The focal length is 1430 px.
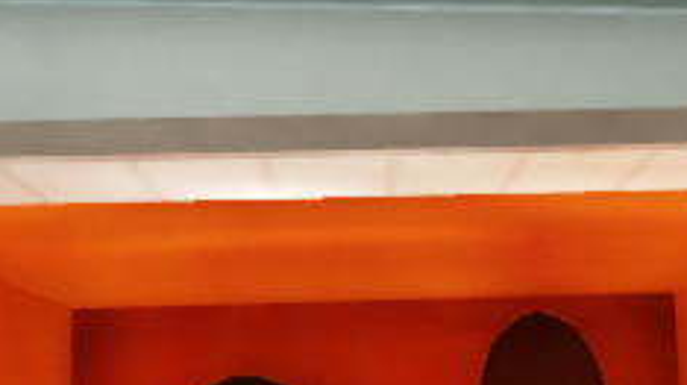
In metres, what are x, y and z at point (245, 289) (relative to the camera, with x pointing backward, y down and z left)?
(-0.143, 0.010, 0.010)

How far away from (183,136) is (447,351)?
3.59 inches

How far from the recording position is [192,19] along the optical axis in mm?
170

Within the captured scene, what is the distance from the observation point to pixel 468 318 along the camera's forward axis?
15.9cm

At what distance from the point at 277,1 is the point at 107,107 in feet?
0.077

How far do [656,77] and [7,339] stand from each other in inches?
3.20

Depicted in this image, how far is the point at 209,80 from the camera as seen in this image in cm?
16.9

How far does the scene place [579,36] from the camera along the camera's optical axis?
0.554ft

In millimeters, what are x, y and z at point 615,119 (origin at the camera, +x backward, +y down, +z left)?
(-72, -4, -14)

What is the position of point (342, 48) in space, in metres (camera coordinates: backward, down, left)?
(-0.169, -0.017, 0.000)

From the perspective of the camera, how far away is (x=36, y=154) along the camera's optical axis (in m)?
0.072

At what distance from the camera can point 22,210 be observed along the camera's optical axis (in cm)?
8.8

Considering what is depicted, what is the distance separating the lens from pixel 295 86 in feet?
0.553

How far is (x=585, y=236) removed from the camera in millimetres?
107

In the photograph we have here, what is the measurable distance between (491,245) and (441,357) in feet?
0.163

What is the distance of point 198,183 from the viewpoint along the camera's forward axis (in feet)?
0.261
